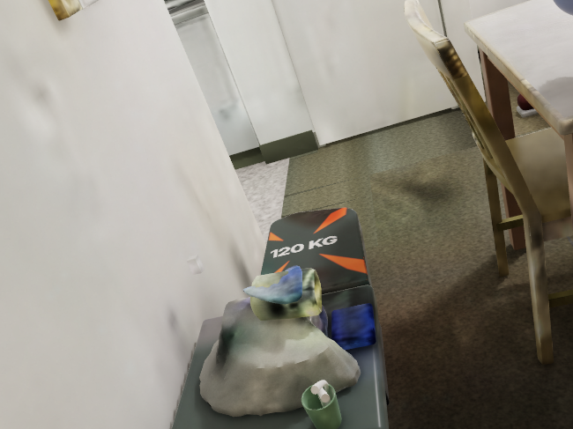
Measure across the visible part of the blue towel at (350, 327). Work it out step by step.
True span ≈ 8.8 cm
Opposite edges: (331, 331), (374, 323)
Span in the image = √((374 − 331)² + (331 − 323)²) = 44 px
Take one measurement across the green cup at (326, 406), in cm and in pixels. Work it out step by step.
True span ≈ 5.4 cm
Opposite edges: (306, 412), (338, 404)
Span in the image = √((338 − 306)² + (412 − 404)²) = 33 px
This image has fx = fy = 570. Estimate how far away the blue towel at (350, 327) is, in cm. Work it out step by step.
Depth = focal length × true span ÷ span in the image = 570 × 8.8 ÷ 44 = 114.0 cm
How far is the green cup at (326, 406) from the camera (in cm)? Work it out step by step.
Depth = focal length × true span ÷ span in the image = 570 × 5.4 ÷ 33 = 93.3 cm
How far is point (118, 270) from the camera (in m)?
1.123
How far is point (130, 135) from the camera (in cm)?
131.8
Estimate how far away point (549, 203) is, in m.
1.269
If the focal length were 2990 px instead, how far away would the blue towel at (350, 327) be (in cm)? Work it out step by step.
Depth = focal length × true span ÷ span in the image = 2990 × 8.8 ÷ 44 = 598.0 cm
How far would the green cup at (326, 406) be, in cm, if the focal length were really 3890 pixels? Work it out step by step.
Depth = focal length × true span ÷ span in the image = 3890 × 5.4 ÷ 33 = 636.5 cm
